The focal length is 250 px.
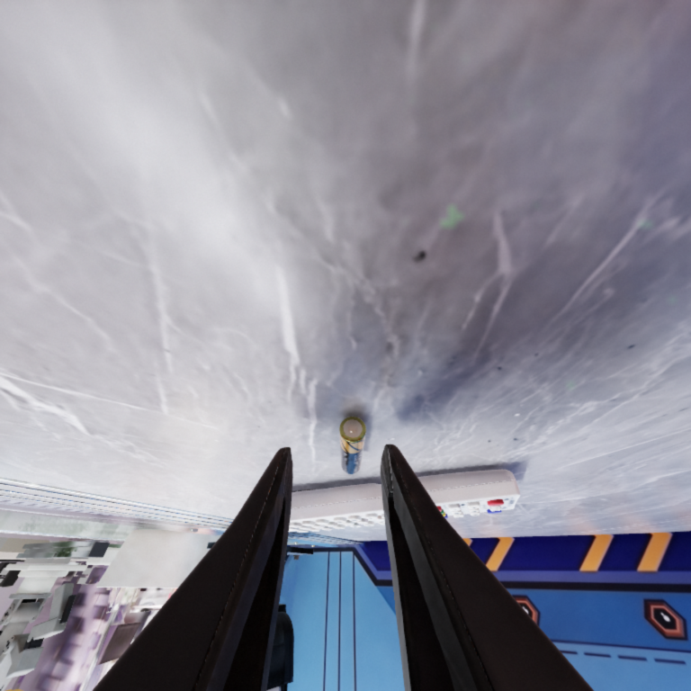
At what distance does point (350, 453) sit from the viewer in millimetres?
103

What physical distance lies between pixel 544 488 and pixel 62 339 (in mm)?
277

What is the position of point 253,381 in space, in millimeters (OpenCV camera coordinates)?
(-30, 12, 83)

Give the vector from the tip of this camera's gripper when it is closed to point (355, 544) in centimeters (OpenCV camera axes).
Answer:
(3.0, 47.1, 55.6)

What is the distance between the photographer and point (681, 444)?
0.395 ft

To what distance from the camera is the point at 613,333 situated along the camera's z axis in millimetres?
65

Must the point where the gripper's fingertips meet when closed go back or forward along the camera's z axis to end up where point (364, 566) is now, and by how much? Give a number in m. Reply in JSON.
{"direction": "forward", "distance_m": 0.519}

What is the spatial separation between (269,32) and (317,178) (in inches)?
0.59

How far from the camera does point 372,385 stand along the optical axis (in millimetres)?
85

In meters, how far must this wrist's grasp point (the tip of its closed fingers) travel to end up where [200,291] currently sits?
0.074

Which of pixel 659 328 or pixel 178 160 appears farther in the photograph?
pixel 659 328

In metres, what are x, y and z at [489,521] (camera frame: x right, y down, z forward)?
(0.183, 0.223, 0.320)

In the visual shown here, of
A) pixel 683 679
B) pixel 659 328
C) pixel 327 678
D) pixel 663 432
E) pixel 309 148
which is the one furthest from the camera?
pixel 327 678

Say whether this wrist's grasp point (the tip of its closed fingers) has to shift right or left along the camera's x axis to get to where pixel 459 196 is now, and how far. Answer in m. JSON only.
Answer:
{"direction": "right", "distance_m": 0.022}

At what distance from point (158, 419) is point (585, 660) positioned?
0.736 meters

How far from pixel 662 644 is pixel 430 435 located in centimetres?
67.3

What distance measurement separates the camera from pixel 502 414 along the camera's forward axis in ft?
0.326

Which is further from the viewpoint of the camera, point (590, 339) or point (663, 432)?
point (663, 432)

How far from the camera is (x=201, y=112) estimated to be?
1.34 inches

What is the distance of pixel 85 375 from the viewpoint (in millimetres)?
81

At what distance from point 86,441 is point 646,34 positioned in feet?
0.672

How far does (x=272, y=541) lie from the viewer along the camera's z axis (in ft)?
0.211

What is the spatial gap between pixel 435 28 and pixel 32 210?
0.221 feet

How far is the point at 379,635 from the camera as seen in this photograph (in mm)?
531

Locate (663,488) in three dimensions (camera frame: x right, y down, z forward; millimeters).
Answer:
(232, 104, 184)

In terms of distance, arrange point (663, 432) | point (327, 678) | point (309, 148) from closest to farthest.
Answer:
point (309, 148) < point (663, 432) < point (327, 678)
